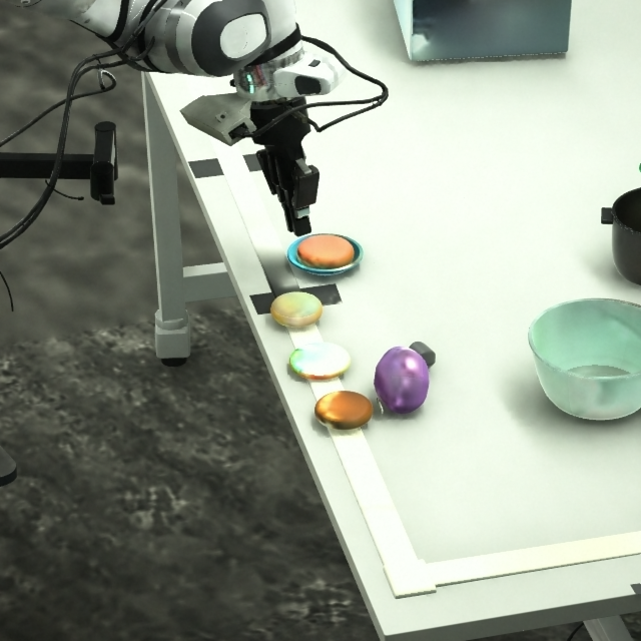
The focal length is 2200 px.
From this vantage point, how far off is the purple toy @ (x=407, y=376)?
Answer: 2.43 metres
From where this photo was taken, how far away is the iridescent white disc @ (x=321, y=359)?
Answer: 2.54 metres
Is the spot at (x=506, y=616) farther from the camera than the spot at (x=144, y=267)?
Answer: no
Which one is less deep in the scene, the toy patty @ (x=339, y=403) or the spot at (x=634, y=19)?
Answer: the toy patty @ (x=339, y=403)
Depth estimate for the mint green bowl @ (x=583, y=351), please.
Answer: 2.52 metres
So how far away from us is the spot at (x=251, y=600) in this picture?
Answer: 3.43 metres
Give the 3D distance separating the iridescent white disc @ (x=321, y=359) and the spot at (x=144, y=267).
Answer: 1.80 metres
